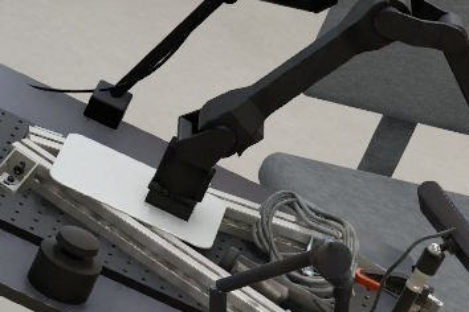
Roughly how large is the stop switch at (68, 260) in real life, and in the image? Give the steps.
Real size ~ 9.3 cm
Edges: (51, 298), (83, 230)
Apparent size = sqrt((83 - 51)**2 + (298 - 230)**2) = 75 px
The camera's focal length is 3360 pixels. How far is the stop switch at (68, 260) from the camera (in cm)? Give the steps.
Distance = focal length * real size / apparent size = 3360 * 9.3 / 75 = 416.6 cm
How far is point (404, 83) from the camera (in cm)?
546.4
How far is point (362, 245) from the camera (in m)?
4.59
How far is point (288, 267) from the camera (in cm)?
399.5
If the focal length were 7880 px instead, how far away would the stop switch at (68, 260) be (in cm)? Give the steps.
Distance = focal length * real size / apparent size = 7880 * 9.3 / 75 = 977.1 cm
